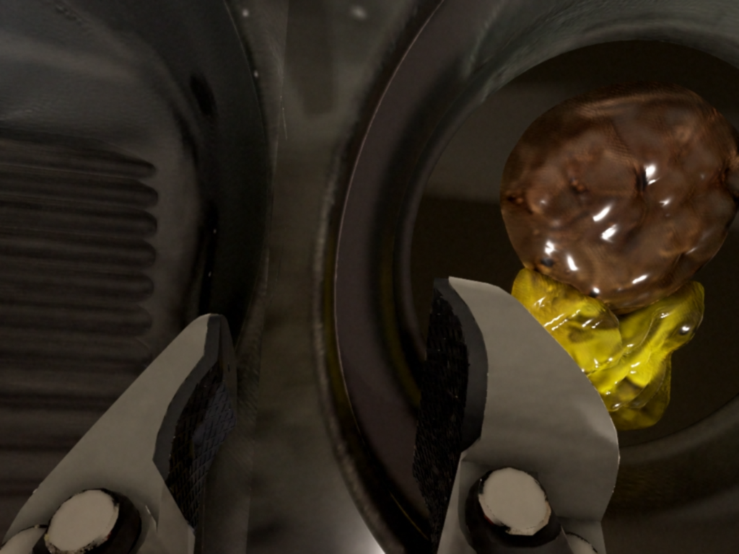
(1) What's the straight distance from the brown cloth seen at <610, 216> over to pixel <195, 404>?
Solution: I get 31.3 centimetres.
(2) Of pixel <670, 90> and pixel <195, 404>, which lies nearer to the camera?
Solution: Pixel <195, 404> is in front.
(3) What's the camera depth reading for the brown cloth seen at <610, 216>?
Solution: 31.5 centimetres or so.
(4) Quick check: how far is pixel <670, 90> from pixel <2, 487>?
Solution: Roughly 46.6 centimetres.
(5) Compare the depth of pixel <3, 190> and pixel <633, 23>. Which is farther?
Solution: Pixel <633, 23>.
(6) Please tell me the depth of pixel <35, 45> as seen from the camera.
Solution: I'd say 27.6 centimetres.
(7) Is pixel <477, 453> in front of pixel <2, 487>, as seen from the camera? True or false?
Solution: True.
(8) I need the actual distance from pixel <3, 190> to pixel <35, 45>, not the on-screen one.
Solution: It's about 9.8 centimetres.
